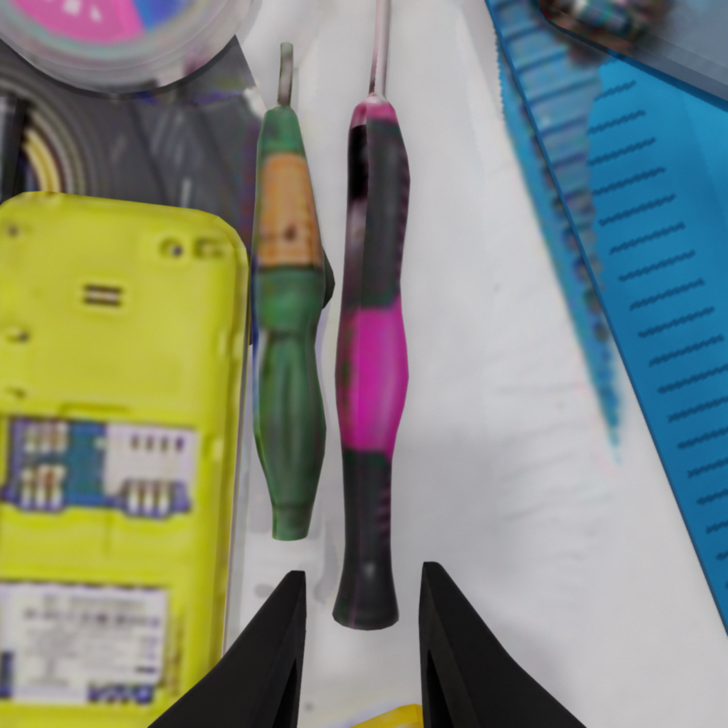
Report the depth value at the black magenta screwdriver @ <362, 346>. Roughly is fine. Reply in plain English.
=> Measured from the camera, the black magenta screwdriver @ <362, 346> is 4 inches away.
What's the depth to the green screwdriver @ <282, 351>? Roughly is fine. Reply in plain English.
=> The green screwdriver @ <282, 351> sits 4 inches from the camera.
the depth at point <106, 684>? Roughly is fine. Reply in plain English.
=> The estimated depth of point <106, 684> from the camera is 4 inches.
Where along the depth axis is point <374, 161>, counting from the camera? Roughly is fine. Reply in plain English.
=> The estimated depth of point <374, 161> from the camera is 4 inches.
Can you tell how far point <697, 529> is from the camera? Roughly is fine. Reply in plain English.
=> Relative to the camera, point <697, 529> sits at a depth of 5 inches.
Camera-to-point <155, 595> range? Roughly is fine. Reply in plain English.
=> Point <155, 595> appears at a camera distance of 4 inches.
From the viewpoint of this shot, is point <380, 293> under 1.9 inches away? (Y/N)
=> N
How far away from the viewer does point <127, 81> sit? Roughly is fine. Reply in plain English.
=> From the lens, point <127, 81> is about 4 inches away.
